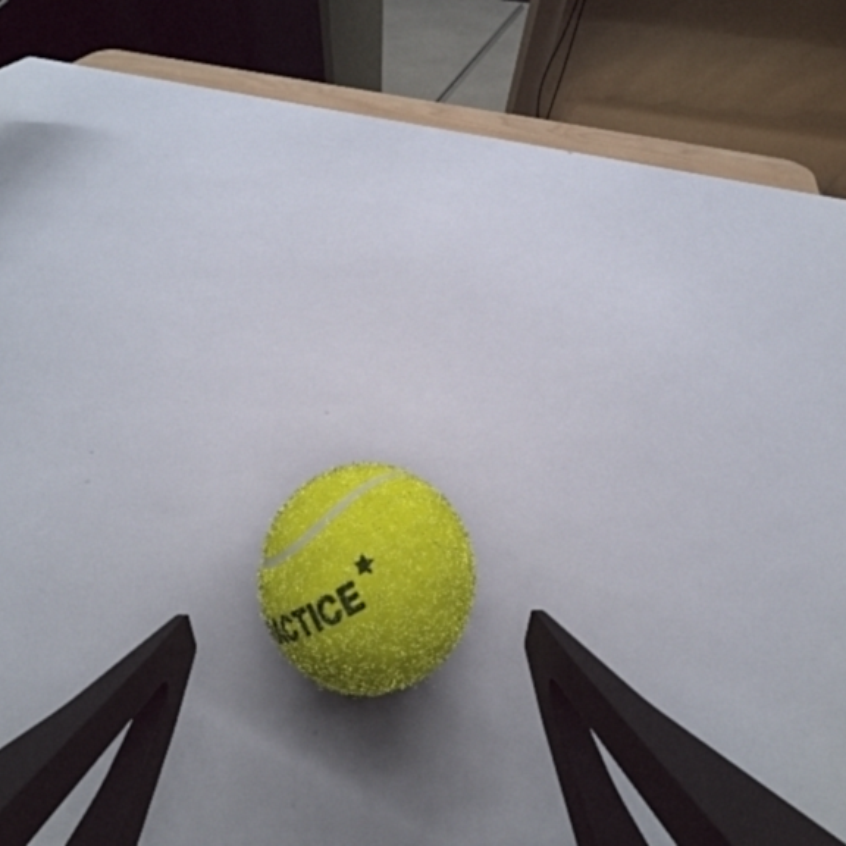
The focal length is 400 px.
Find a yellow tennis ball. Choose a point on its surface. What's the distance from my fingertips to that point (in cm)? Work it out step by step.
Where the fingertips would meet: at (358, 628), depth ≈ 10.8 cm
Yellow tennis ball: at (398, 610), depth ≈ 9.6 cm
Ahead = object depth - fingertip depth = 9.6 - 10.8 = -1.2 cm
Right of the fingertips ≈ 1.0 cm
Down from the fingertips ≈ -1.1 cm
Straight-line distance = √(ahead² + right² + down²) = √((-1.2)² + 1.0² + (-1.1)²) = 1.9 cm
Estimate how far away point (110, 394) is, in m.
0.205
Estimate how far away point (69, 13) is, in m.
1.130
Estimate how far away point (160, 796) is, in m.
0.124
